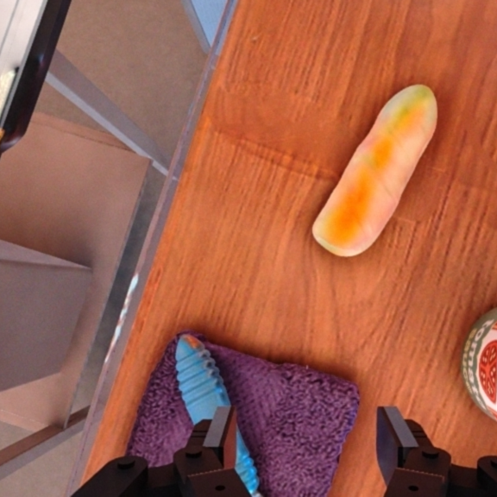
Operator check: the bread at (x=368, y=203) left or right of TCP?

To bring the tool in line with the bread, nudge it right.

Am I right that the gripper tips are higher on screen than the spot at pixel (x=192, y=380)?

No.

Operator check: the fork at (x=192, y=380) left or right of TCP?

To bring the tool in line with the fork at (x=192, y=380), nudge it left.

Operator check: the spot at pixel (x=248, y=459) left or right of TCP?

To bring the tool in line with the spot at pixel (x=248, y=459), nudge it left.

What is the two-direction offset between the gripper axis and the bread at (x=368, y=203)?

The in-plane displacement from the gripper axis to the bread at (x=368, y=203) amounts to 0.034 m to the right and 0.085 m up.

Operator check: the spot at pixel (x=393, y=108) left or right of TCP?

To bring the tool in line with the spot at pixel (x=393, y=108), nudge it right.

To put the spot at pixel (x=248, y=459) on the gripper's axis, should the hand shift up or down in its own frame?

For pointing at the spot at pixel (x=248, y=459), the required vertical shift in the gripper frame is down.

